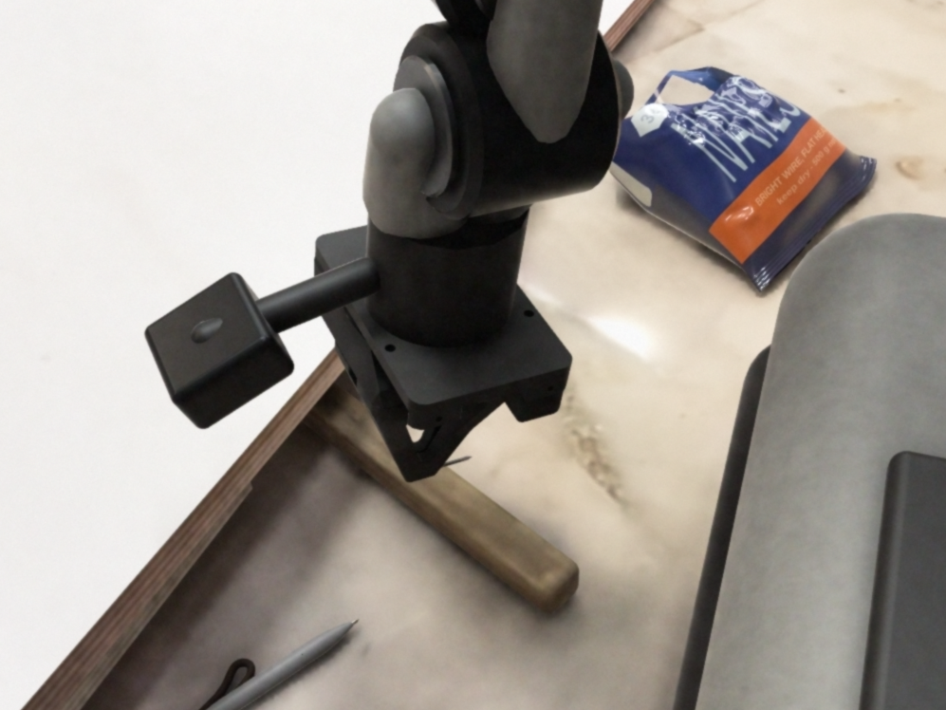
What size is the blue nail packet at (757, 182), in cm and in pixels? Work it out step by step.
Physical size ≈ 12.6 cm
Endpoints: (646, 102), (821, 228)
Size in pixels = √((821 - 646)² + (228 - 102)²) = 216 px
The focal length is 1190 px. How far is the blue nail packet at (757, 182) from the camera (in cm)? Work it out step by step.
Depth = focal length · physical size / size in pixels = 1190 · 12.6 / 216 = 69.4 cm
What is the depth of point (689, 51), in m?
0.832
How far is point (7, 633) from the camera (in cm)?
46.5
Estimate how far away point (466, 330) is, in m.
0.429
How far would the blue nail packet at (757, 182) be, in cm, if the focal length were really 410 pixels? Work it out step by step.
Depth = focal length · physical size / size in pixels = 410 · 12.6 / 216 = 23.9 cm
